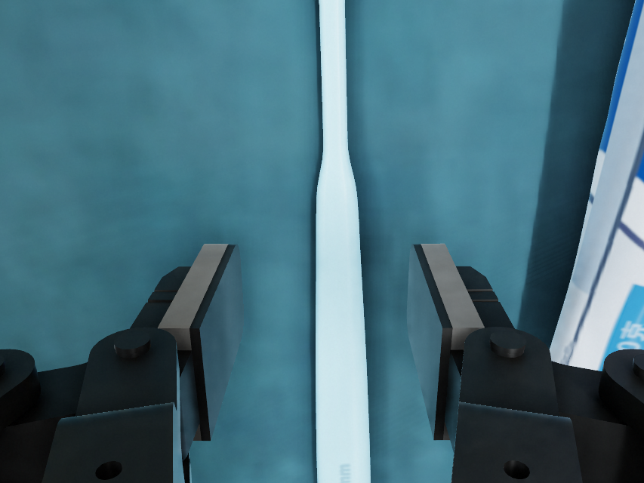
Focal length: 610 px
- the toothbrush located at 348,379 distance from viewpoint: 0.16 m
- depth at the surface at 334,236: 0.15 m
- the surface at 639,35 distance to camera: 0.11 m
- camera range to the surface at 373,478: 0.19 m
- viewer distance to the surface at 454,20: 0.13 m
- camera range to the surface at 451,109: 0.14 m
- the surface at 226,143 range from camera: 0.15 m
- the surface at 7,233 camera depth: 0.15 m
